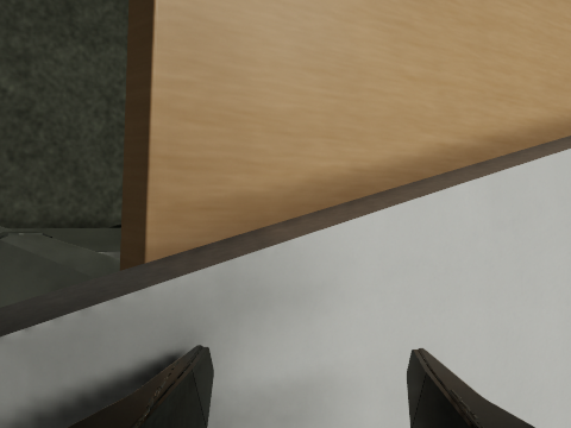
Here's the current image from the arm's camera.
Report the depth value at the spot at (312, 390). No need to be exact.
Approx. 18 centimetres

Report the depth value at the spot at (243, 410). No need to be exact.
Approx. 16 centimetres

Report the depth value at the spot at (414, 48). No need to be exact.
Approx. 22 centimetres

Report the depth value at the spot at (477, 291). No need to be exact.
Approx. 22 centimetres

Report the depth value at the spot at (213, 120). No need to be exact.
Approx. 18 centimetres

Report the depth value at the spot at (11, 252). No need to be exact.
Approx. 36 centimetres

